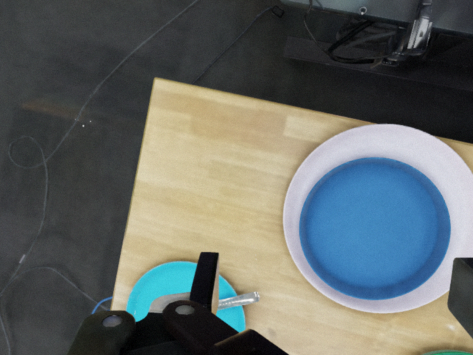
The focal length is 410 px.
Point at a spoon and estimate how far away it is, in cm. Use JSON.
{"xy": [248, 296], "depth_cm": 55.9}
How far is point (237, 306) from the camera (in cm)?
56.3
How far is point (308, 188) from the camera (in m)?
0.547
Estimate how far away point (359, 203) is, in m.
0.536
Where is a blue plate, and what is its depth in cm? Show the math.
Position in the image: (380, 204)
Edge pixels: (299, 228), (450, 228)
Size in the image = 450 - 299 = 151 px
True size ≈ 18.6 cm
Depth = focal length · true size / size in the image = 410 · 18.6 / 151 = 50.5 cm
